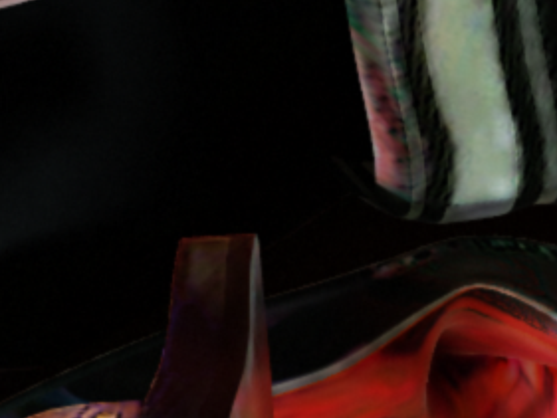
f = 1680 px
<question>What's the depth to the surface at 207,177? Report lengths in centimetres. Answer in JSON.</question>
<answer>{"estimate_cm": 35.1}</answer>
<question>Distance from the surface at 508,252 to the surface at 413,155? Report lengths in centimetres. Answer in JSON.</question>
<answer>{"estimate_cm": 2.4}</answer>
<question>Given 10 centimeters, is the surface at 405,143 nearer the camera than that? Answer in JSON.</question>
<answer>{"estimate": false}</answer>
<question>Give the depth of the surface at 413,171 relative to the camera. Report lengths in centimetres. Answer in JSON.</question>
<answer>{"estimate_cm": 29.1}</answer>
